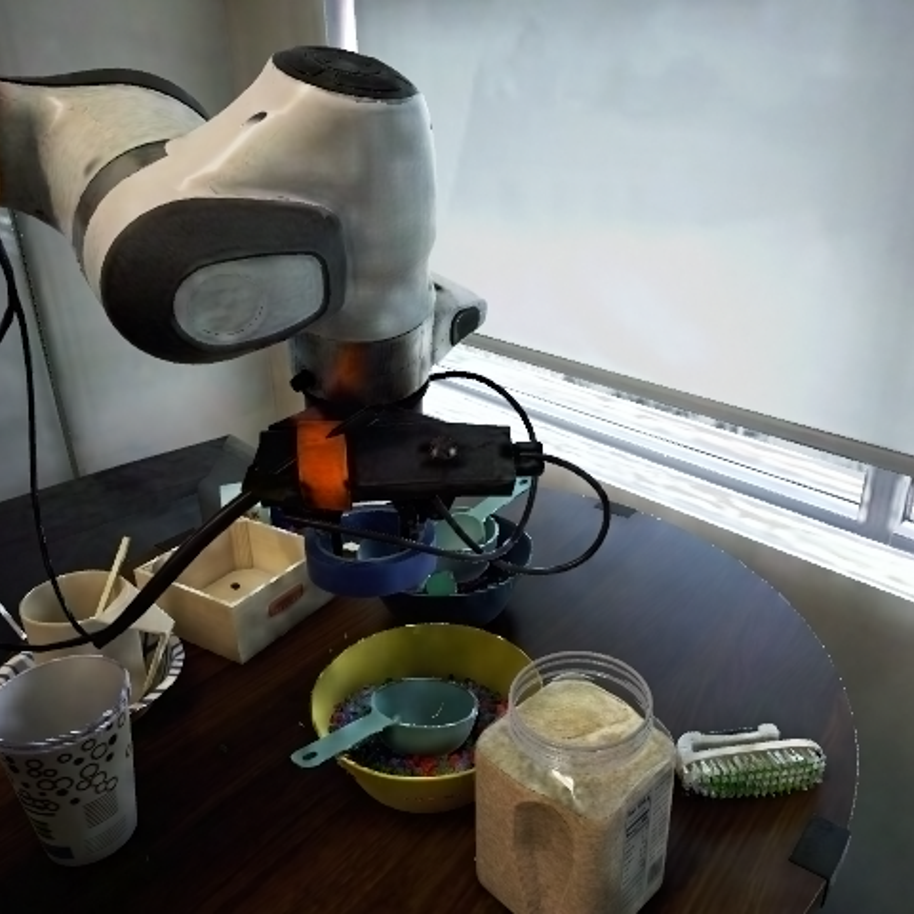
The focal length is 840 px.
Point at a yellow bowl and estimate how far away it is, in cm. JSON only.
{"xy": [450, 655], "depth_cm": 71.8}
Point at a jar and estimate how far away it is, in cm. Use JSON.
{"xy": [591, 743], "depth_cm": 52.1}
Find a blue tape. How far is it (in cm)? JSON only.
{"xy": [358, 585], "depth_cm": 59.3}
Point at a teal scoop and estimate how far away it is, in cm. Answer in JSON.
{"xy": [446, 720], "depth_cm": 67.6}
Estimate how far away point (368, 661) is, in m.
0.70
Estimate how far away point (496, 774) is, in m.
0.51
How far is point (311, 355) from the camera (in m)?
0.47
